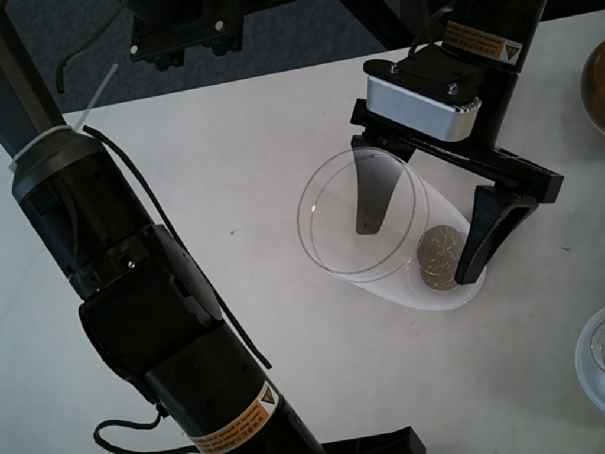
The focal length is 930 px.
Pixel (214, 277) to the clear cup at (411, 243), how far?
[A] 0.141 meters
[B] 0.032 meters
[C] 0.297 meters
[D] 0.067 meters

[C]

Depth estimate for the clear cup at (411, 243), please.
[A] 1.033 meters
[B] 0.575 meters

[B]

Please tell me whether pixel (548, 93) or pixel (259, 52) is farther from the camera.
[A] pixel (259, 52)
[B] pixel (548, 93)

[A]

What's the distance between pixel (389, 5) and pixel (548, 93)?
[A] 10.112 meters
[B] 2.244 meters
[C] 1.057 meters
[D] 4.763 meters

[C]

